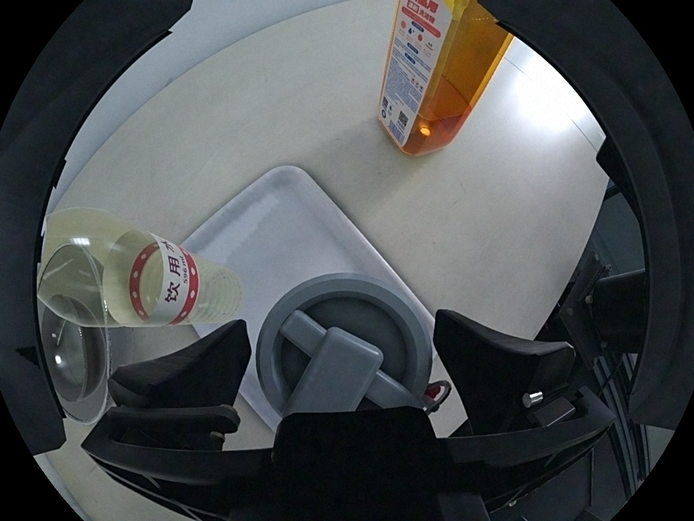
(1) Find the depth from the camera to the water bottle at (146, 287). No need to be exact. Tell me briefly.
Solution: I'd estimate 9 cm.
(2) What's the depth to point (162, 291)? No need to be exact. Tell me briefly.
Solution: Somewhere near 11 cm.
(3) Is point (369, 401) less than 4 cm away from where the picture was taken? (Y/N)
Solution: N
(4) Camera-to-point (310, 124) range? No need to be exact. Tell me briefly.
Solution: About 29 cm.
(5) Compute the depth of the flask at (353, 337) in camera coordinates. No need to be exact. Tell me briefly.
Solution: It's about 10 cm away.
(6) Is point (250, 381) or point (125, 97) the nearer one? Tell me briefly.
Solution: It looks like point (250, 381) is nearer.
